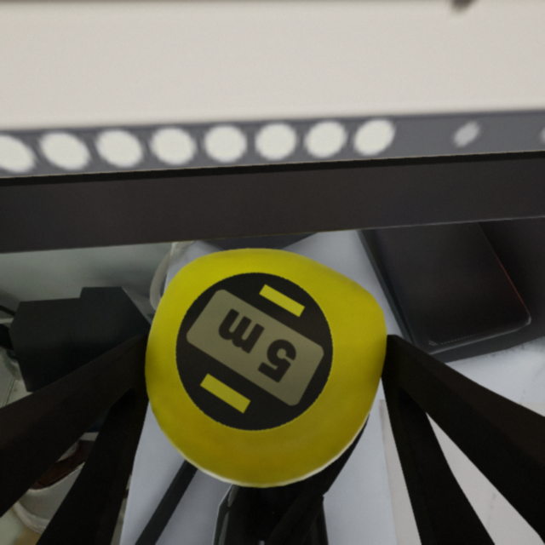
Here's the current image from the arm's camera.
[request] The surface at (x=235, y=500) from the yellow tape measure near (x=249, y=384), distance, in inches?
[reply] 2.7 in
[request] how much deeper in the frame is the surface at (x=450, y=323) than the surface at (x=423, y=508)
In inches, please.
[reply] 3.6 in
[request] Guess how far the yellow tape measure near (x=249, y=384) is from the lens. In inches, please.
[reply] 3.4 in
[request] Find the depth of the surface at (x=235, y=500). In inches, please.
[reply] 5.0 in
